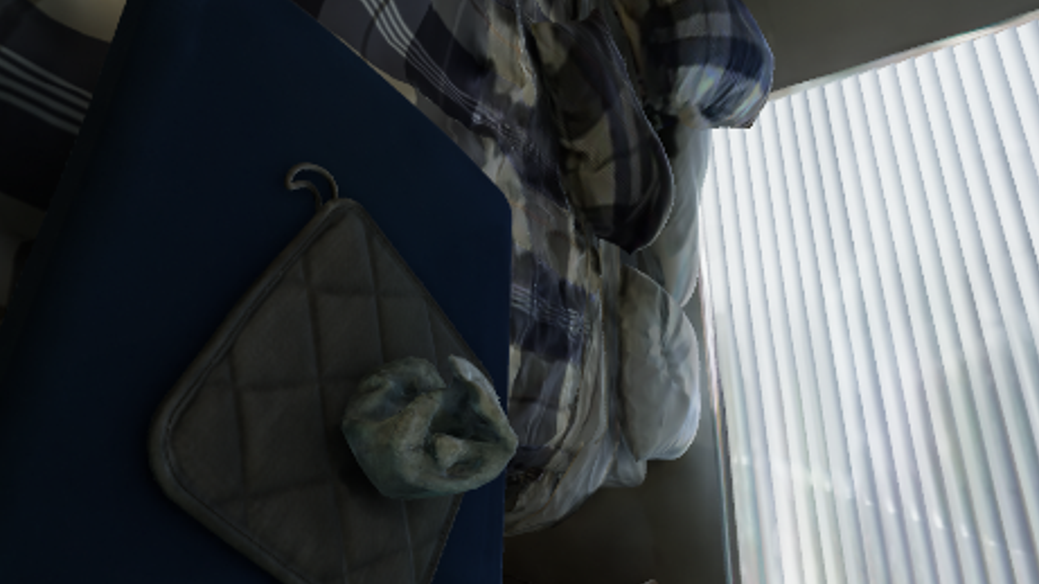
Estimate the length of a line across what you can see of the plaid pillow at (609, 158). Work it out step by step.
True size ≈ 48.1 cm
Edges: (565, 23), (640, 249)
Size in the image = √((640 - 565)² + (249 - 23)²) = 238 px
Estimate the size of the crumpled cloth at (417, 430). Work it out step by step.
True size ≈ 8.2 cm
Edges: (356, 458), (495, 396)
Size in the image = √((495 - 356)² + (458 - 396)²) = 152 px
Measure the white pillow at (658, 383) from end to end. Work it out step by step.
True size ≈ 36.5 cm
Edges: (658, 284), (658, 457)
Size in the image = 457 - 284 = 173 px
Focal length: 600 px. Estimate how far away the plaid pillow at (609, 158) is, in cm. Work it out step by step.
Distance = focal length · true size / size in the image = 600 · 48.1 / 238 = 121.3 cm
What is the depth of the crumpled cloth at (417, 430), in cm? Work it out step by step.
Distance = focal length · true size / size in the image = 600 · 8.2 / 152 = 32.4 cm
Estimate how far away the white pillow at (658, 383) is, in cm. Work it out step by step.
Distance = focal length · true size / size in the image = 600 · 36.5 / 173 = 126.6 cm
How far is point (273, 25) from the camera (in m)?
0.372
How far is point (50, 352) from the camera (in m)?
0.245
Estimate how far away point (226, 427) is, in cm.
28.8
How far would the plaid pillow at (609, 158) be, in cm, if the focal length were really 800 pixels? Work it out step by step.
Distance = focal length · true size / size in the image = 800 · 48.1 / 238 = 161.7 cm
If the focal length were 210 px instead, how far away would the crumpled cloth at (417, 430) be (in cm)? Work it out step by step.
Distance = focal length · true size / size in the image = 210 · 8.2 / 152 = 11.3 cm
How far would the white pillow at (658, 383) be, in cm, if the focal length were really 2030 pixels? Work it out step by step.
Distance = focal length · true size / size in the image = 2030 · 36.5 / 173 = 428.3 cm
